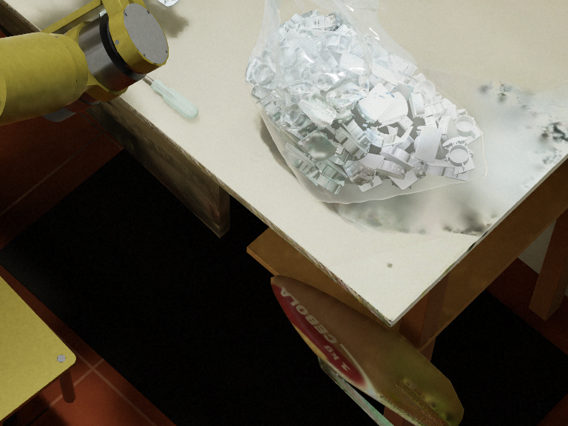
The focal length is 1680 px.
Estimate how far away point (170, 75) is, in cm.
211.2
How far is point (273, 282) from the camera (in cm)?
226.6
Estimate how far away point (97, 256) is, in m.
2.902
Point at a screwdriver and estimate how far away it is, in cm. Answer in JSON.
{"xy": [181, 106], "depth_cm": 206.6}
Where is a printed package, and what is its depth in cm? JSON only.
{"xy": [321, 322], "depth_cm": 224.5}
